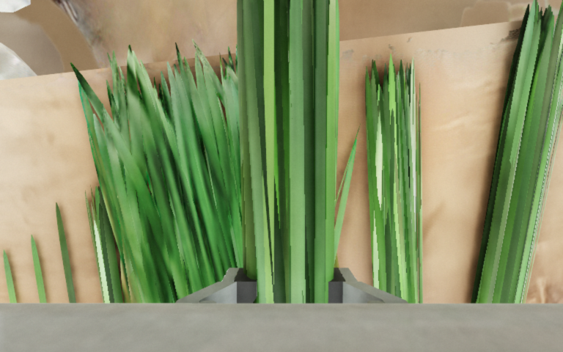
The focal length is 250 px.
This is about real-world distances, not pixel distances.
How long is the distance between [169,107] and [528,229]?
28.2 cm

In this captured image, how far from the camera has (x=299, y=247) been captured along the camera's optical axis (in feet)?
0.312

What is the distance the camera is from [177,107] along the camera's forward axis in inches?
7.00

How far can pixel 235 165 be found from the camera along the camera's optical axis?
0.174 metres

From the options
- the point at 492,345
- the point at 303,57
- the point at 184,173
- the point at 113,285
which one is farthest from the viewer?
the point at 113,285

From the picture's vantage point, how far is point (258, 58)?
95mm

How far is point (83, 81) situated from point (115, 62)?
27 millimetres

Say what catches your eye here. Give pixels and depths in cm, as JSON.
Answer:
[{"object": "single green leaf", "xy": [10, 281], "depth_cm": 20.8}]

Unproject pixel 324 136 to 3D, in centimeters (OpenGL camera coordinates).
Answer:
(1.7, 1.6, -9.8)

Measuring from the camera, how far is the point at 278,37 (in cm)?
9.6

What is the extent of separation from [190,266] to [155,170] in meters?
0.073

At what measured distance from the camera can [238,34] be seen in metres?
0.104

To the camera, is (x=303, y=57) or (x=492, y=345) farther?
(x=303, y=57)

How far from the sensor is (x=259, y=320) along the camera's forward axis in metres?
0.060

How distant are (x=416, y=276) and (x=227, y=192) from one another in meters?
0.157

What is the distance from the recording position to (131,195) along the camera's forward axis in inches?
7.07

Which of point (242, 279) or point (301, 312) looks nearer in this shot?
point (301, 312)

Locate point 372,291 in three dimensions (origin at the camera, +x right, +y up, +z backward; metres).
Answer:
(0.033, -0.043, -0.091)
